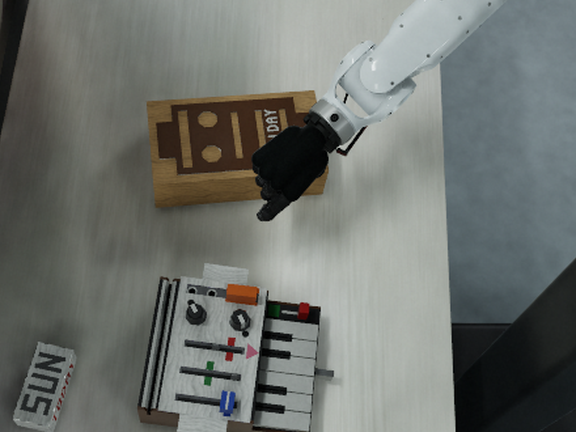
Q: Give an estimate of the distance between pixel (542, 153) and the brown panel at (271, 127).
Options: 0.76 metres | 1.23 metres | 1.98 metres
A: 1.23 metres
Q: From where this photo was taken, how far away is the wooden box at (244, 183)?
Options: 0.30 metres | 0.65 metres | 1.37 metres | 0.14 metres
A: 1.37 metres
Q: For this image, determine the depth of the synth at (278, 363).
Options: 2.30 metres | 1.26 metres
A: 1.26 metres
